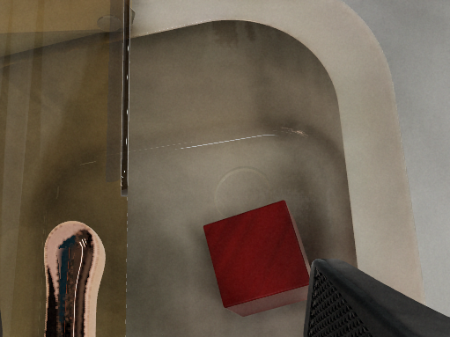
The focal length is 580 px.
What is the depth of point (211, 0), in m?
0.276
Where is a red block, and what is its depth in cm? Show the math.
Pixel: (253, 251)
Edge pixels: (214, 271), (303, 247)
Size in pixels = sqrt((303 - 214)**2 + (271 - 247)**2) = 92 px
Actual size ~ 5.0 cm
Depth = focal length * actual size / size in pixels = 580 * 5.0 / 92 = 31.5 cm
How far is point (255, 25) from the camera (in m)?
0.291
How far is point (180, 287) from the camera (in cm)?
38.1
